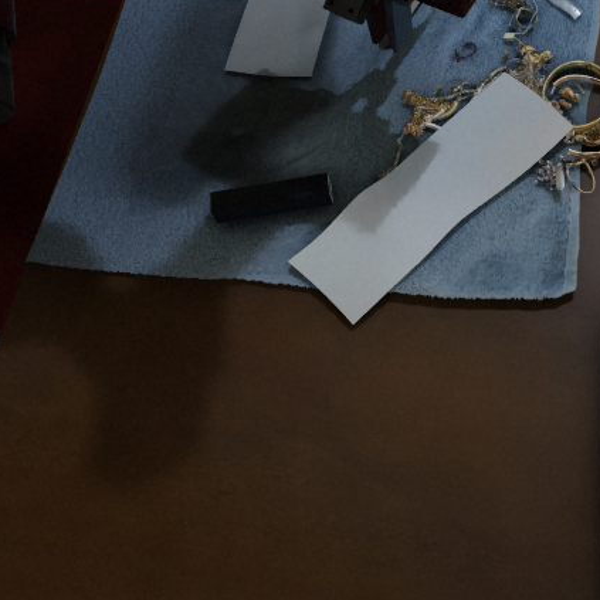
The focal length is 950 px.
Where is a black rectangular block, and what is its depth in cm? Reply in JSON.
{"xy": [251, 200], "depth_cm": 71.3}
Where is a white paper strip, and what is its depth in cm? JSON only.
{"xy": [409, 192], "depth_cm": 71.3}
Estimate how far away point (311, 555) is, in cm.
61.6
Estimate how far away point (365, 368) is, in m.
0.670
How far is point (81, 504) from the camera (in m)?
0.646
